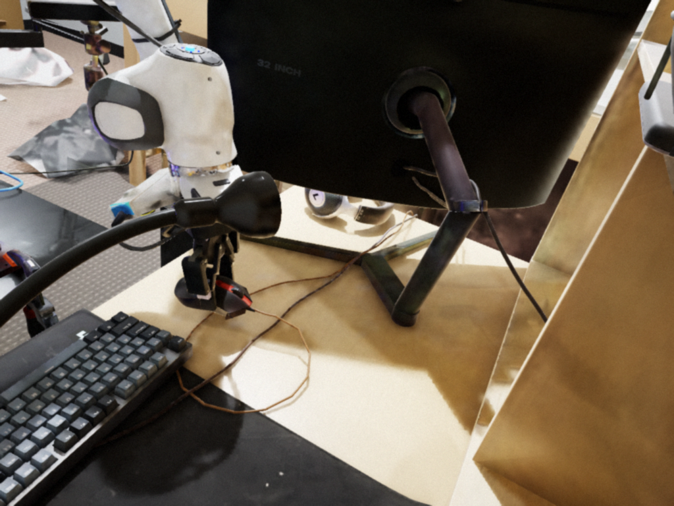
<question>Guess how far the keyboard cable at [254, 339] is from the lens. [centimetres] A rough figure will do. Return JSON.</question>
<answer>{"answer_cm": 77}</answer>
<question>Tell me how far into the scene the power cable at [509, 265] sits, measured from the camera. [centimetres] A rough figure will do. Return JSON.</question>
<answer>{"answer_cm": 67}</answer>
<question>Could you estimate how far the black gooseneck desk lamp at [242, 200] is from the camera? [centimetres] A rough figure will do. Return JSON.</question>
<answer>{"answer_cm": 23}</answer>
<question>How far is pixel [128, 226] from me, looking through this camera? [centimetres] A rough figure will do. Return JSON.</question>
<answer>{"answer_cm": 21}</answer>
